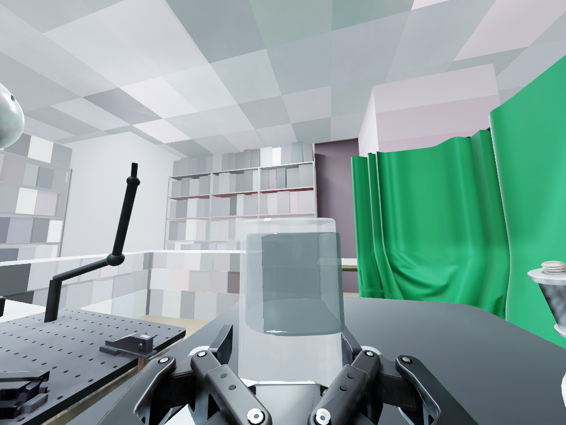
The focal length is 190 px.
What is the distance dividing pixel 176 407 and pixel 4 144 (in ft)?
1.351

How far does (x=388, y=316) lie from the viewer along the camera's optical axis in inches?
18.76

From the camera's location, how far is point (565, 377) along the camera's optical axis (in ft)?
0.278

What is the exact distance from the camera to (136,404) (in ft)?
0.252

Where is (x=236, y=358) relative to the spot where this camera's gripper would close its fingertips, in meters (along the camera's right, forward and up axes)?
(-0.080, 0.151, -0.143)

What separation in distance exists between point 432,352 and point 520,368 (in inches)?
4.34

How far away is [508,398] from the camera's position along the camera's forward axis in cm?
23.4

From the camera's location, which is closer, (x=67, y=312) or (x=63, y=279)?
(x=63, y=279)

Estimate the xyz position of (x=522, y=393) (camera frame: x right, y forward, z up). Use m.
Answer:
(0.310, 0.241, -0.233)

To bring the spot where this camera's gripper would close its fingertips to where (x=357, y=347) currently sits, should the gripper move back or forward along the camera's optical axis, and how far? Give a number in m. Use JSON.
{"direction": "back", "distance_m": 0.045}

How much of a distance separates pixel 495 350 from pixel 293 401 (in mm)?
478

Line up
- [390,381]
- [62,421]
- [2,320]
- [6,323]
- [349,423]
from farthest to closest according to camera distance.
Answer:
[2,320], [6,323], [62,421], [390,381], [349,423]

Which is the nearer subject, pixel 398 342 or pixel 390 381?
pixel 390 381

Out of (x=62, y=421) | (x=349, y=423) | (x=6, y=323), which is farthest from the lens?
(x=6, y=323)

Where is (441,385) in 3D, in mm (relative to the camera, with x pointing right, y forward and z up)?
(74, 87, -80)

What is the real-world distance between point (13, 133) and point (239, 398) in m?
0.433

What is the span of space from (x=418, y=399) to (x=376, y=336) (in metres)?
0.344

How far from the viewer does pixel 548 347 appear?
0.337 meters

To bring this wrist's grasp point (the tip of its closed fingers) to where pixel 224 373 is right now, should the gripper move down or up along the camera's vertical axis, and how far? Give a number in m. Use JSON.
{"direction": "up", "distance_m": 0.028}

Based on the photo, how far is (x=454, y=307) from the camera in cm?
52.5

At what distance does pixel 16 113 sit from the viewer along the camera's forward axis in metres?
0.252

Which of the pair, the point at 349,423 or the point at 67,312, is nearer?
the point at 349,423

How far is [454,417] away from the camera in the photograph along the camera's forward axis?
7.2 cm

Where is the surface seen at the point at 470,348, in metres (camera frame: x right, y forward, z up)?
(0.337, 0.336, -0.245)

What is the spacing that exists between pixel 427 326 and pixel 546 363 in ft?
0.513

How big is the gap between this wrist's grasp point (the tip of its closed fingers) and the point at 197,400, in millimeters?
85

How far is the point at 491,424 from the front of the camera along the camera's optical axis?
202mm
